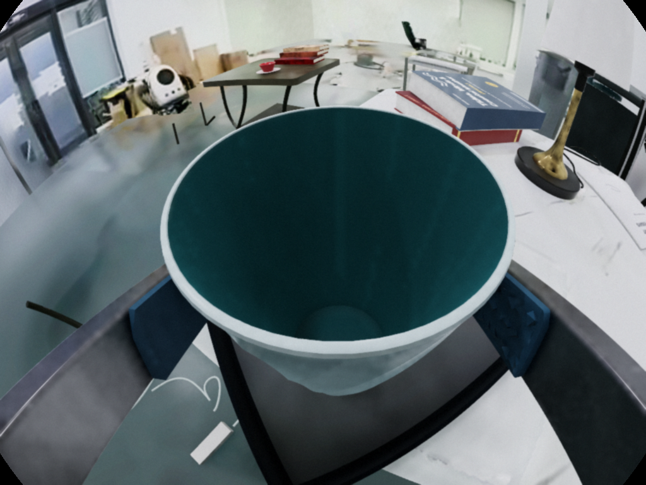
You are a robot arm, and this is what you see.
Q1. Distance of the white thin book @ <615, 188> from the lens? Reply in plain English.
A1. Relative to the camera, the white thin book @ <615, 188> sits at a depth of 30.9 cm.

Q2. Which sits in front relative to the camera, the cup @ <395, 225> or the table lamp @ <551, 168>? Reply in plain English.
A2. The nearer to the camera, of the cup @ <395, 225> and the table lamp @ <551, 168>, is the cup.

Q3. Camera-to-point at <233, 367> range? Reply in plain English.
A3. The estimated depth of the point at <233, 367> from the camera is 16.2 cm.

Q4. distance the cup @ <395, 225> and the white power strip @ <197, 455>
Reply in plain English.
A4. A string stretched from the cup @ <395, 225> to the white power strip @ <197, 455> would measure 97.1 cm.

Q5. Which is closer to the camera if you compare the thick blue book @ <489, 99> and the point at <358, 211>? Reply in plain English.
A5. Comparing the thick blue book @ <489, 99> with the point at <358, 211>, the nearer to the camera is the point at <358, 211>.

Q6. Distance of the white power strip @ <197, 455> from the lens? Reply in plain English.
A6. The white power strip @ <197, 455> sits 60.9 cm from the camera.

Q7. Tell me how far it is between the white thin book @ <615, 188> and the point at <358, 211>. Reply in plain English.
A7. A string stretched from the white thin book @ <615, 188> to the point at <358, 211> would measure 64.7 cm.

